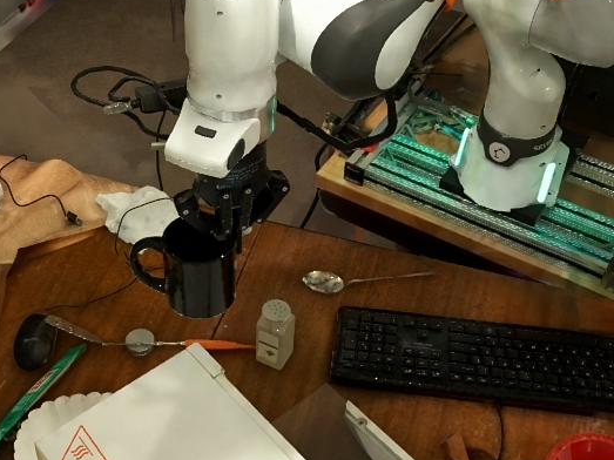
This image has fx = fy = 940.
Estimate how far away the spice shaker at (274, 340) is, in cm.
137.2
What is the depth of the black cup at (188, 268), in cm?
111.2
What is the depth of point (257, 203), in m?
1.057
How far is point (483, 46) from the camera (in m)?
1.934
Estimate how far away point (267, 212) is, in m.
1.040
